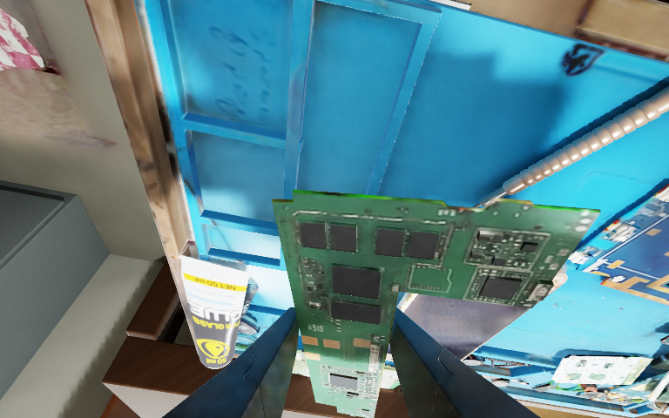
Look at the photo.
- Out of the large green circuit board at (323, 255) and the white circuit board at (603, 367), which one is the farther away?
- The white circuit board.
- How far back from the lens is the surface at (117, 322)?
- 58.1in.
- how far is it the white circuit board at (603, 367) to the large green circuit board at (323, 255)
- 11.8in.
